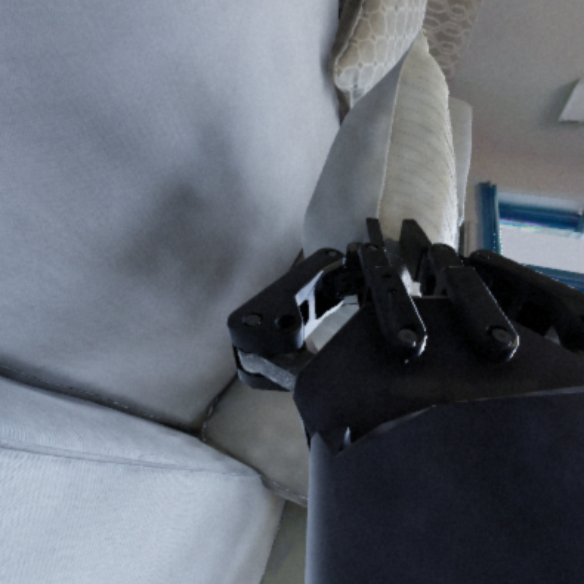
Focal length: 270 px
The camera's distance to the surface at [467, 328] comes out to 7.1 cm.
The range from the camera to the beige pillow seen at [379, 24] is 50.8 cm.
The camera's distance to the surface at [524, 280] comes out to 8.7 cm.
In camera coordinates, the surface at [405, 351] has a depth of 6.5 cm.
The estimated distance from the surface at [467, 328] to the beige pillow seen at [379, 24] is 74.4 cm.
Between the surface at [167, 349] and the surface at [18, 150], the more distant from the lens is the surface at [167, 349].
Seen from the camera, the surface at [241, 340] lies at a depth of 8.5 cm.
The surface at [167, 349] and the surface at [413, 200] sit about 34.7 cm from each other.
